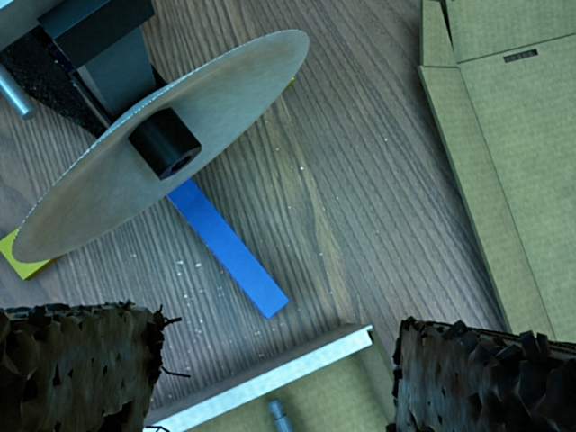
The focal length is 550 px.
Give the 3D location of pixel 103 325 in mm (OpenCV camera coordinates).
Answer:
(-19, 11, 57)

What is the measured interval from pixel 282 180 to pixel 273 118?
4.1 cm

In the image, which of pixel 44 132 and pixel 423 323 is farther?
pixel 44 132

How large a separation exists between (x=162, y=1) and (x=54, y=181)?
0.134 meters

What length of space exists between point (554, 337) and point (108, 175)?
0.920 feet

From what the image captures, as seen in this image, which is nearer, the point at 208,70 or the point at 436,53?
the point at 208,70

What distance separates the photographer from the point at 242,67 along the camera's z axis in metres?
0.204

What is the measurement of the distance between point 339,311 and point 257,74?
16.5 centimetres

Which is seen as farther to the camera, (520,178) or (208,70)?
(520,178)

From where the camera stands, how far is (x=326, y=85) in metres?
0.358

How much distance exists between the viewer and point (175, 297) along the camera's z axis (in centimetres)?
32.7

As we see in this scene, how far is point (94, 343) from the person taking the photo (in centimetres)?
5.4

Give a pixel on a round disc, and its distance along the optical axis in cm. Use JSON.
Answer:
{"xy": [141, 149], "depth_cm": 21.4}

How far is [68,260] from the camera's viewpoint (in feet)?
1.064

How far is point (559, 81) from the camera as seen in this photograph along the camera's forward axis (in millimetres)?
372

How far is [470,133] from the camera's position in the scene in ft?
1.155

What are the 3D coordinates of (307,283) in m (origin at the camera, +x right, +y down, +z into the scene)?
(0.012, 0.041, 0.336)

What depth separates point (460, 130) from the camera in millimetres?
347
